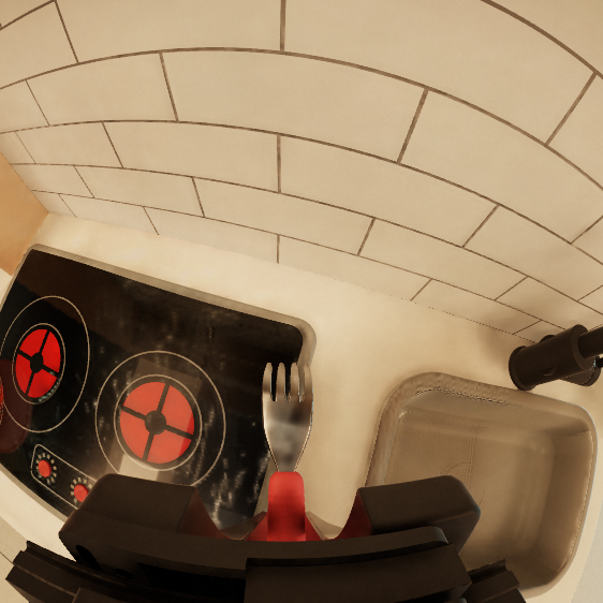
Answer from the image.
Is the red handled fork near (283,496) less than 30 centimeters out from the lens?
Yes
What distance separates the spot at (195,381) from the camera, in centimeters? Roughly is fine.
About 18 centimeters
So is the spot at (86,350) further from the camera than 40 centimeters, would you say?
No
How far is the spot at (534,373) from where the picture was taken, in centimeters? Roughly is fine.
About 17 centimeters
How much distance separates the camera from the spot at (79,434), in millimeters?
About 153 millimeters
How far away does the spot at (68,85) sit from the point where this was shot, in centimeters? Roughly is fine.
About 9 centimeters
